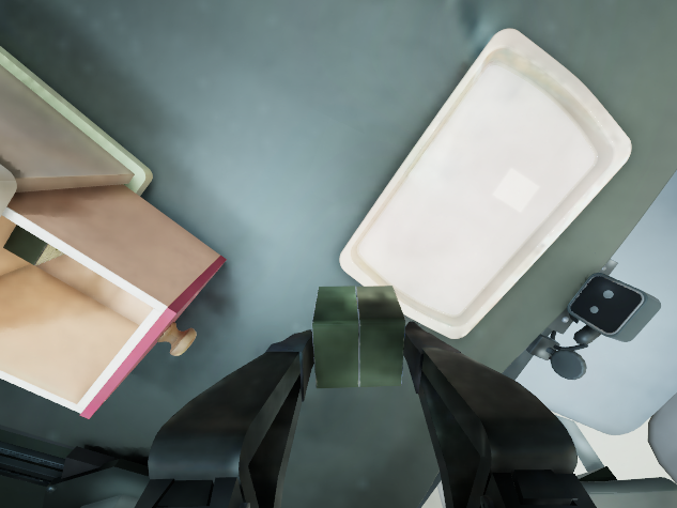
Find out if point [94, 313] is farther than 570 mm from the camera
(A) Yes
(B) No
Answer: (B) No
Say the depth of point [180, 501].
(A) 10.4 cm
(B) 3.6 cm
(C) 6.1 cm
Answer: (C) 6.1 cm
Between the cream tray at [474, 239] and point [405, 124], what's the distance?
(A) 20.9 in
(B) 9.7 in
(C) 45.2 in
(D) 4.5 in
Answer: (D) 4.5 in
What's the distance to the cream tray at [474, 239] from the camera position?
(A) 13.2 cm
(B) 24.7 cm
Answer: (B) 24.7 cm
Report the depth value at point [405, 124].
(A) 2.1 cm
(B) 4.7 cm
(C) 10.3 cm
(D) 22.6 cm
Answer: (D) 22.6 cm
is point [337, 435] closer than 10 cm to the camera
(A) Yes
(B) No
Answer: (B) No
